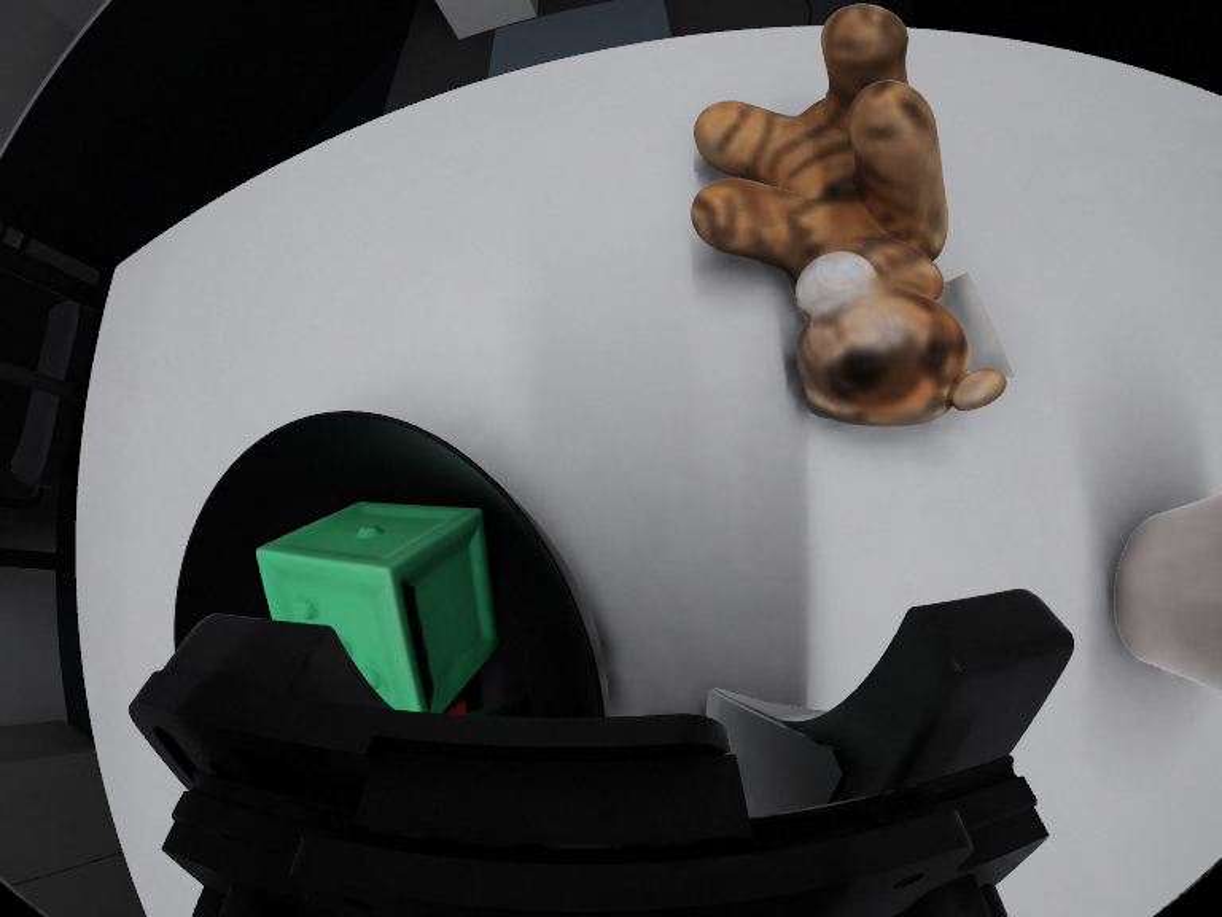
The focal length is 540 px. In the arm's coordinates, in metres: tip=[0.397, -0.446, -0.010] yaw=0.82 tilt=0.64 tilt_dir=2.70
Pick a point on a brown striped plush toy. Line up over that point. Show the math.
Brown striped plush toy: at (867, 280)
Where the gripper would land: (637, 679)
Gap right in the image ≈ 0.080 m
Gap up in the image ≈ 0.118 m
Image right, in the arm's axes = (cos(yaw), sin(yaw)) = (cos(0.82), sin(0.82)) = (0.682, 0.731)
Image up, in the arm's axes = (-sin(yaw), cos(yaw)) = (-0.731, 0.682)
Move = gap right × image right + gap up × image up = 0.080 × (0.682, 0.731) + 0.118 × (-0.731, 0.682) = (-0.032, 0.139) m
New position = tip + move = (0.397, -0.446) + (-0.032, 0.139) = (0.365, -0.307) m
Length of the move = √((-0.032)² + 0.139²) = 0.143 m
Already lined up (within 0.02 m)? 0.143 ≥ 0.02, so no
